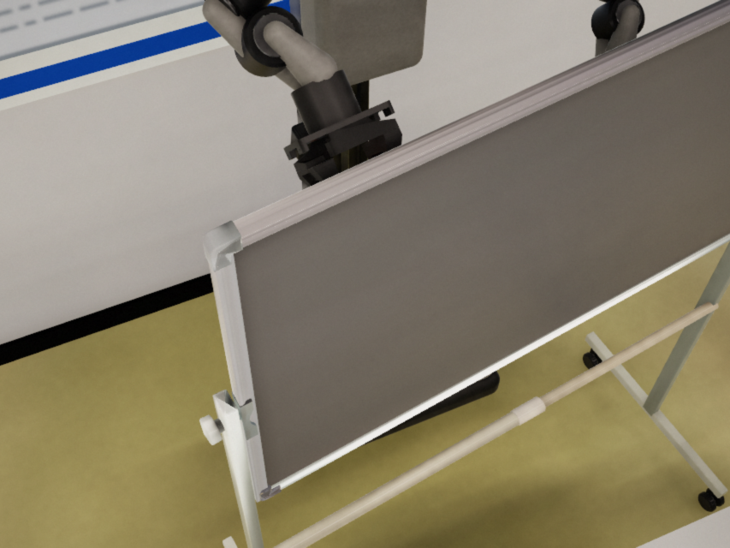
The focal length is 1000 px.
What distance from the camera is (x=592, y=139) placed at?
1.065 metres

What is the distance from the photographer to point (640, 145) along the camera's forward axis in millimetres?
1141

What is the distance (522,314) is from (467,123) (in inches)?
18.88

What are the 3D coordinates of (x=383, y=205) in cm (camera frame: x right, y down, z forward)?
(1.8, -6.3, 93.6)

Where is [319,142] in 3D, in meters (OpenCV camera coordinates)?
(-0.046, -0.132, 1.011)

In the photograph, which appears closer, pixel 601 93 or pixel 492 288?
pixel 601 93

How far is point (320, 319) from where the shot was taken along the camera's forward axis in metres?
1.038

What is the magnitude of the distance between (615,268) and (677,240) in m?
0.121

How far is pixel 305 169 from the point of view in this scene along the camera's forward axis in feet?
3.179

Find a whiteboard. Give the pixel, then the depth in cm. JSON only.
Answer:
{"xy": [501, 270], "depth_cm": 119.2}

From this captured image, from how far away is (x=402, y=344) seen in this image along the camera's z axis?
1.200 meters

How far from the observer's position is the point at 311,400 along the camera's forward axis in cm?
117.9

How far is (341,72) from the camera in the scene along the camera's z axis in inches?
38.01

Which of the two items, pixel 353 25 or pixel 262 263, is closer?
pixel 262 263

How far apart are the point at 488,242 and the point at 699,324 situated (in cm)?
87.7

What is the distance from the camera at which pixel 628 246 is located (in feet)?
4.472

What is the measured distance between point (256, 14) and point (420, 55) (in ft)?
1.941

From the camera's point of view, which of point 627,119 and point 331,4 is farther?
point 331,4
